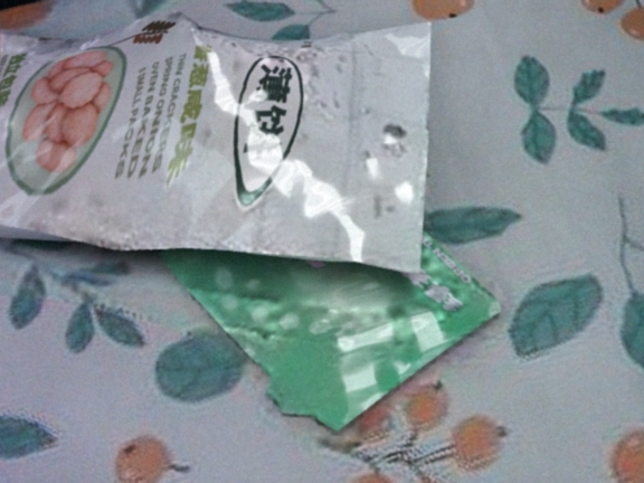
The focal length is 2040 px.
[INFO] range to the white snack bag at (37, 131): 84 centimeters
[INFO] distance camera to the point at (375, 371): 80 centimeters
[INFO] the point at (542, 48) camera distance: 90 centimeters
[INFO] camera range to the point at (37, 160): 83 centimeters
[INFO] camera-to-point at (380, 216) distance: 81 centimeters
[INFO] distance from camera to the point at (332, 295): 82 centimeters
